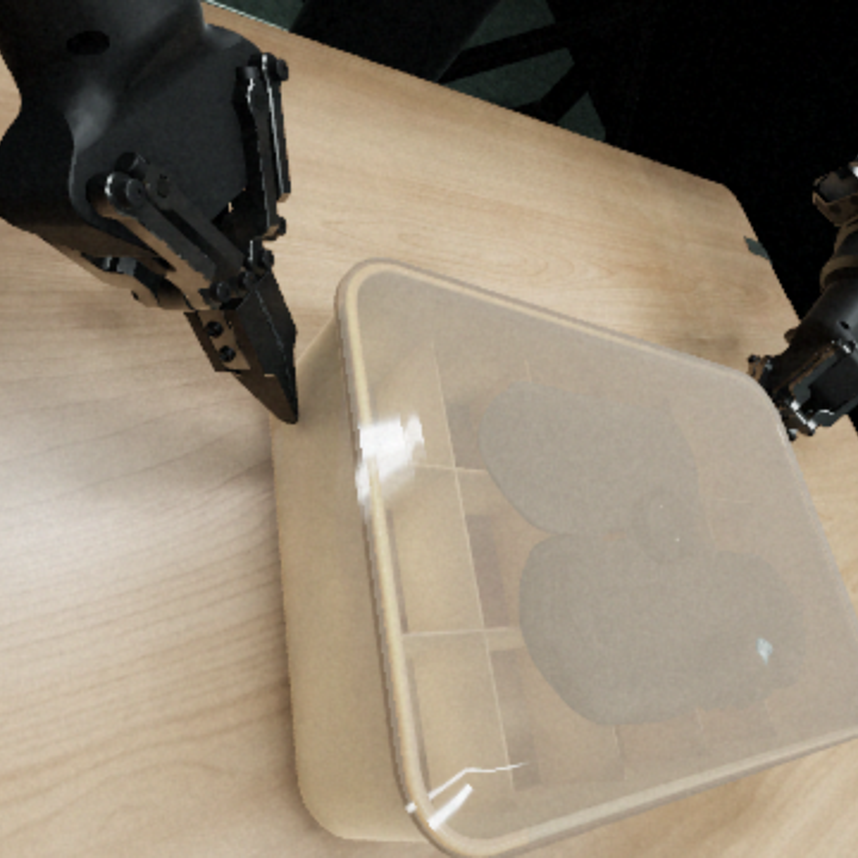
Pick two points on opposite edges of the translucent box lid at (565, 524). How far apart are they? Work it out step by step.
True size ≈ 19.8 cm
Edge pixels: (483, 288), (663, 805)
Apparent size = √((663 - 483)² + (805 - 288)²) = 547 px
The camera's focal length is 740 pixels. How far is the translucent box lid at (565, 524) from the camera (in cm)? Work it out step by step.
Depth = focal length × true size / apparent size = 740 × 19.8 / 547 = 26.8 cm
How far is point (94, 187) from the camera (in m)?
0.166
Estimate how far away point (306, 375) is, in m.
0.276
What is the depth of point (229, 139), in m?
0.214
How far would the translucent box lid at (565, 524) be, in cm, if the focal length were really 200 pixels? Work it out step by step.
Depth = focal length × true size / apparent size = 200 × 19.8 / 547 = 7.2 cm
